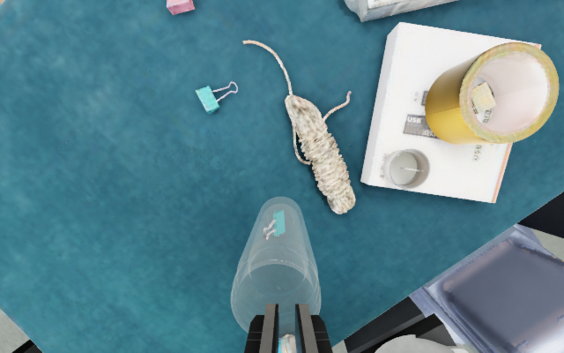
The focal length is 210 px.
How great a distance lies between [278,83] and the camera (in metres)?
0.30

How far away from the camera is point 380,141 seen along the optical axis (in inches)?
11.04

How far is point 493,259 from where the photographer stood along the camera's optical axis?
0.47 metres

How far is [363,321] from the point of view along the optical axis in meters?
0.35

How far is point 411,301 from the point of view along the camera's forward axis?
37.4cm

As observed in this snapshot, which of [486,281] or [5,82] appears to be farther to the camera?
[486,281]

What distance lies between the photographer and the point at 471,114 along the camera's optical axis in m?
0.22

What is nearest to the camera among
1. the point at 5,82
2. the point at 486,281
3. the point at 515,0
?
the point at 515,0

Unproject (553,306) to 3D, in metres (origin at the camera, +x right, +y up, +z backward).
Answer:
(0.444, -0.212, -0.348)

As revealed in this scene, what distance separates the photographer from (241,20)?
0.964 ft

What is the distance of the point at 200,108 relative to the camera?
30.9cm

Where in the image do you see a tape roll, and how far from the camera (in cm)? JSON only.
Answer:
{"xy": [447, 103], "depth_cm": 23.7}

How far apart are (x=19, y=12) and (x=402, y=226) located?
24.72 inches

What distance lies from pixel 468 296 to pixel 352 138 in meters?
0.44

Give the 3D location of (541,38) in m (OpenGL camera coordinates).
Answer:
(0.356, 0.189, -0.292)

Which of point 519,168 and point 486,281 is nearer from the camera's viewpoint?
point 519,168

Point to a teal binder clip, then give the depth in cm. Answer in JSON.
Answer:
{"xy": [211, 103], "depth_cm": 29.9}

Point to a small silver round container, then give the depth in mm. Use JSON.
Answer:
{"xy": [405, 172], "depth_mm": 279}

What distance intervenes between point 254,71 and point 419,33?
0.21 m

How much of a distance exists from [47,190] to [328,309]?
1.562 feet
